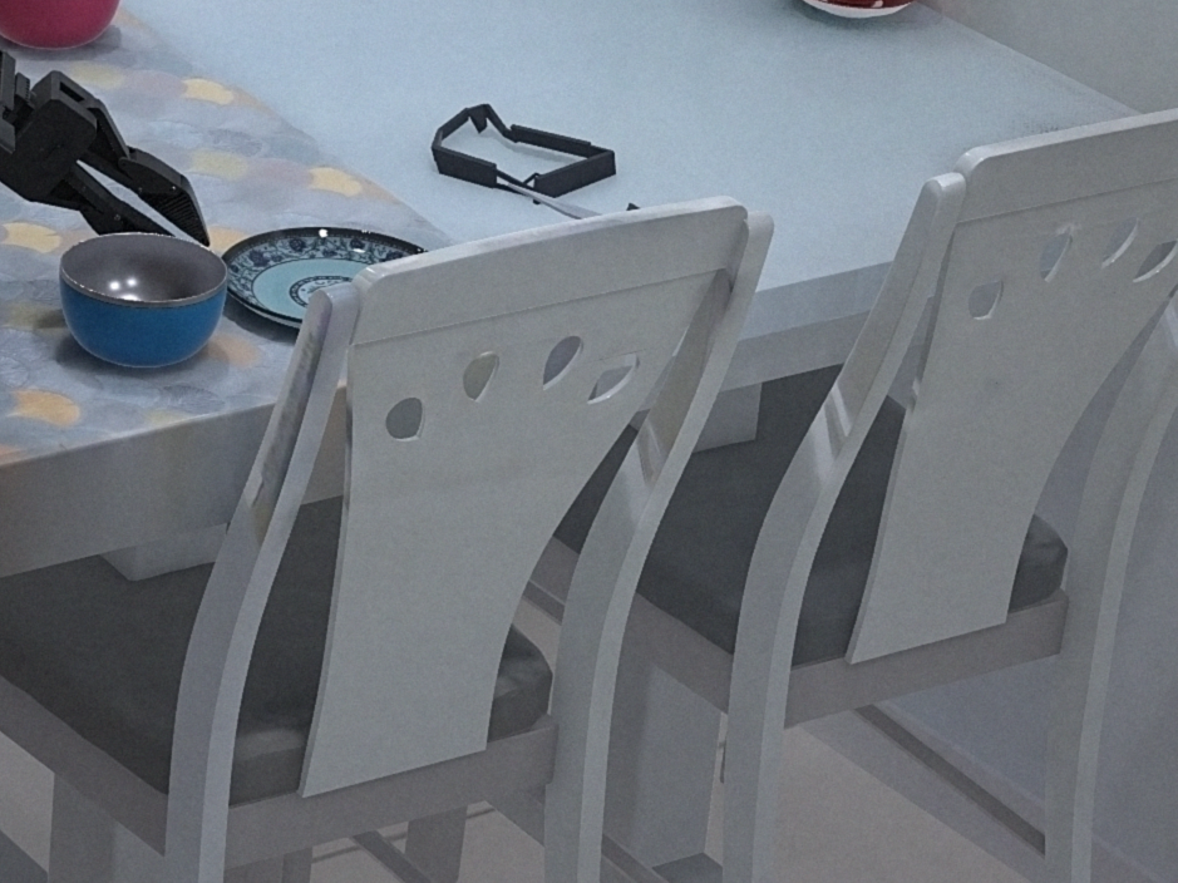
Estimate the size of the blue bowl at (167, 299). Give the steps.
Physical span ≈ 11.8 cm
Opposite edges: (60, 300), (224, 300)
Span in pixels = 224 - 60 = 164 px
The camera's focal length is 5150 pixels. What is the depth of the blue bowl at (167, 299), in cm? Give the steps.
Distance = focal length · physical span / span in pixels = 5150 · 11.8 / 164 = 370.5 cm
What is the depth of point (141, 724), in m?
3.87
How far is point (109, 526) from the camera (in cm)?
364.6
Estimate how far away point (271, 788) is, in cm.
386.7
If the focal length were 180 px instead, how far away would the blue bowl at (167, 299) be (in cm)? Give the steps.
Distance = focal length · physical span / span in pixels = 180 · 11.8 / 164 = 13.0 cm
